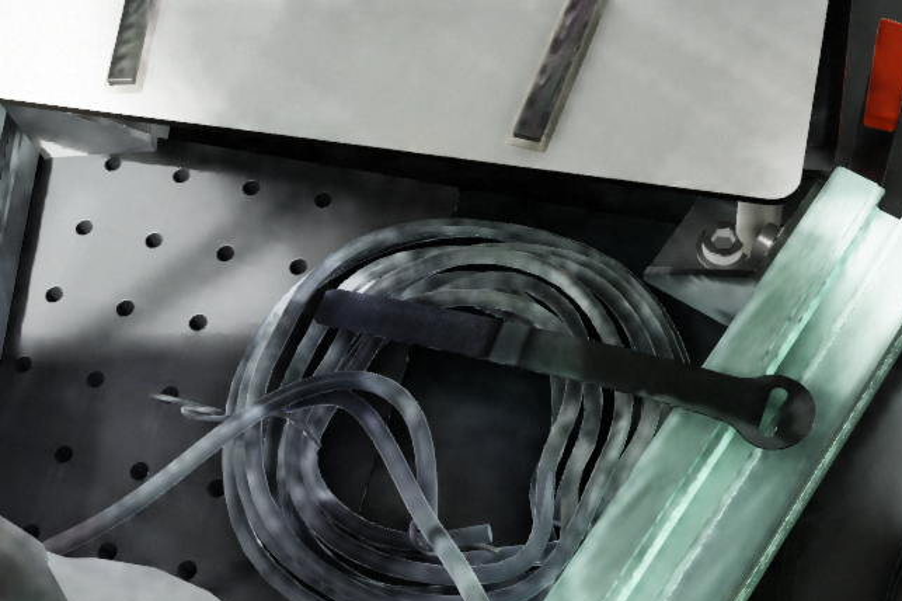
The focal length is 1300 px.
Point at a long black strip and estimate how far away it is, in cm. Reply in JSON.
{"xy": [653, 384], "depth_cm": 34.1}
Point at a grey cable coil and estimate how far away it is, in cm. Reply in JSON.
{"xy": [253, 478], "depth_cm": 36.0}
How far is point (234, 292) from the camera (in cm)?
41.4
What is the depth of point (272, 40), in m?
0.395
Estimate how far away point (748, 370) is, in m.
0.342
